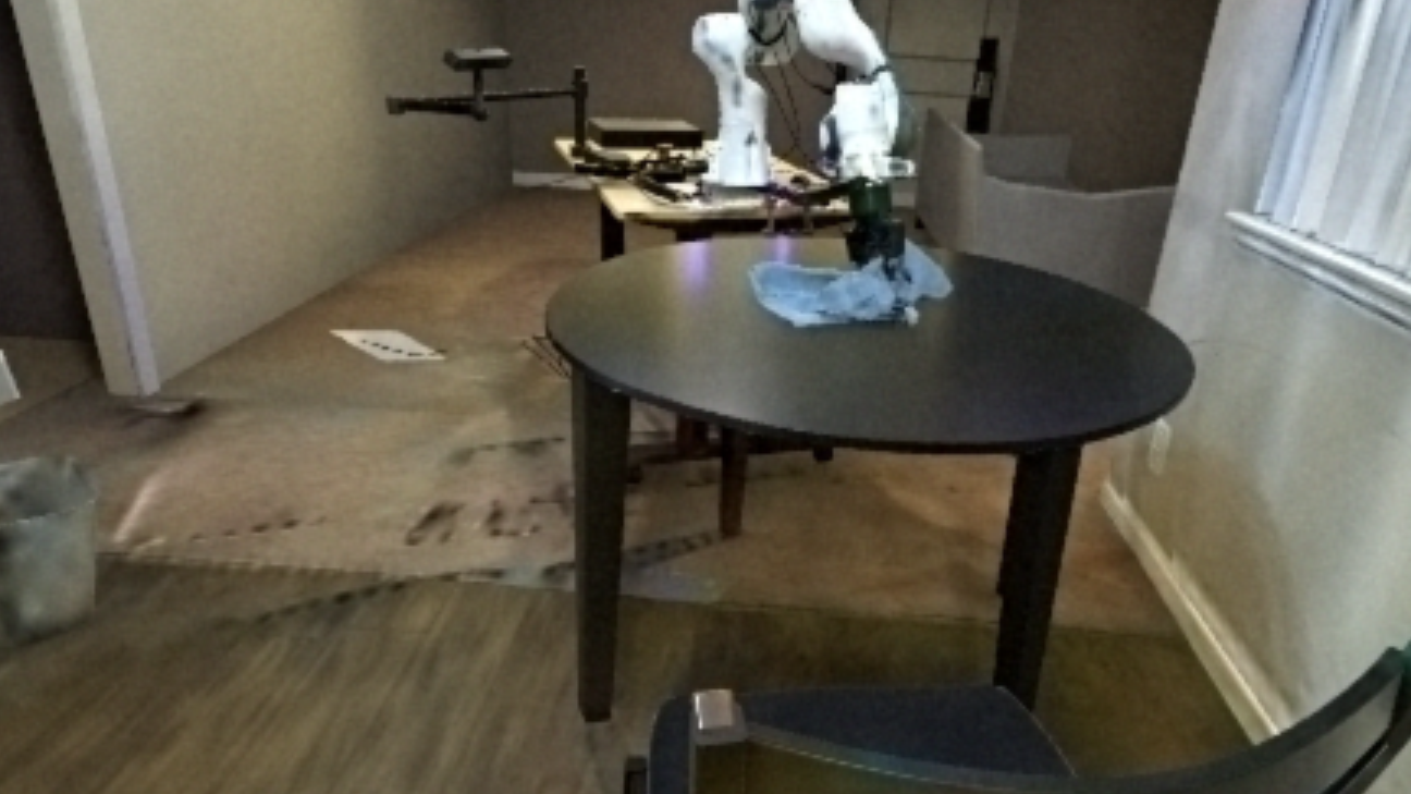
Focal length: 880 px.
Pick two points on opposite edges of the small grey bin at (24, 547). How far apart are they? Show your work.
True span ~ 37.1 cm
Opposite edges: (6, 464), (62, 633)
Span in pixels = sqrt((62 - 6)**2 + (633 - 464)**2) = 178 px
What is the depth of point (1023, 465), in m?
1.20
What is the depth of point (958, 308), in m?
1.56
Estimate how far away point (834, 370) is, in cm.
125.5
